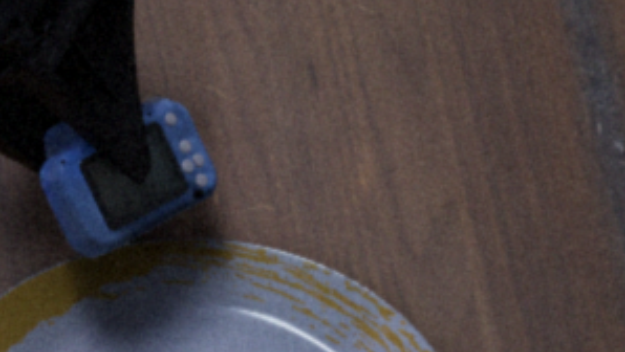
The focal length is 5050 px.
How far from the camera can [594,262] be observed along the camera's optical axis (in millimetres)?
2367

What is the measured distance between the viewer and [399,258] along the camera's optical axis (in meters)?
2.366

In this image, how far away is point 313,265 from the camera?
2342 mm

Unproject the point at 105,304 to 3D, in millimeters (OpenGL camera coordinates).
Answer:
(-96, -60, -2339)

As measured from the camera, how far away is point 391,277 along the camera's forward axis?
2359 mm

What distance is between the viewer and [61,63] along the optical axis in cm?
227.5

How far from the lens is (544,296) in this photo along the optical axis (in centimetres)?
235.4

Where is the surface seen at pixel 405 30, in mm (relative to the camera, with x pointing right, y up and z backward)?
(45, 71, -2452)

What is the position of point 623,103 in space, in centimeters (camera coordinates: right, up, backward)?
(14.9, 3.5, -242.6)

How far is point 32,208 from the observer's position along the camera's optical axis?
7.810 ft

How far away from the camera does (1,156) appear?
7.873 ft

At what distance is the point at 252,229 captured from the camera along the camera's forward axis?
2.375 metres

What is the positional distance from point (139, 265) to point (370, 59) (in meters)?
0.174
